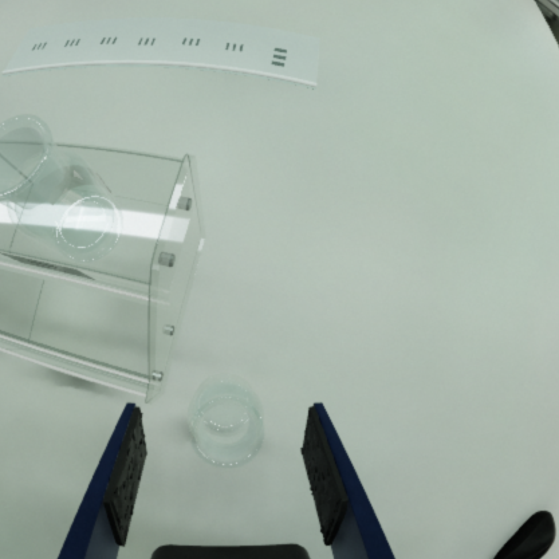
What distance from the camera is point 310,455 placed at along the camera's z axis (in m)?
0.125

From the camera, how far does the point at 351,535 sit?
0.080 metres

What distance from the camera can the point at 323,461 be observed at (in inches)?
4.28

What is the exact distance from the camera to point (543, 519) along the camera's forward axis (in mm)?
250

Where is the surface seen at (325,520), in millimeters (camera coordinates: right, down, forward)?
(18, 77, 97)

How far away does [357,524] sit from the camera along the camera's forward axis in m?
0.079

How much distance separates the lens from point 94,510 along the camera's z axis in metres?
0.072

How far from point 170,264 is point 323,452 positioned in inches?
3.79

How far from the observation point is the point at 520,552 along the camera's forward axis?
0.234 metres

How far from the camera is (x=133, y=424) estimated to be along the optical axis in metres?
0.113

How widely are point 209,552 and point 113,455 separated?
2.93 inches

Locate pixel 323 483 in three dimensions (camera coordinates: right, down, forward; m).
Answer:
(0.017, 0.068, 0.106)

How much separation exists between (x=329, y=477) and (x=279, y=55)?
34.3cm

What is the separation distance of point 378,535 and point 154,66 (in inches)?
14.37
